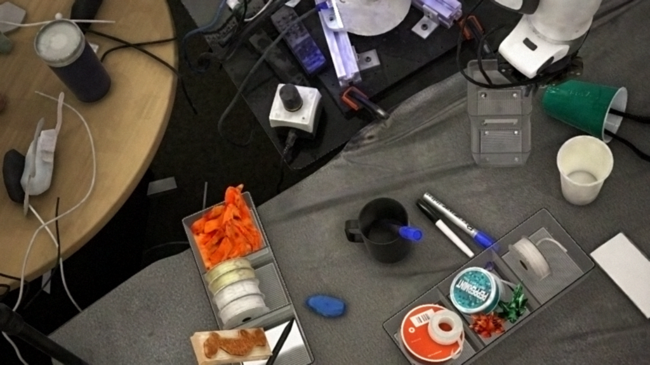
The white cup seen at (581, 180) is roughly 0.08 m across.
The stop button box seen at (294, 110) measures 0.09 m across.
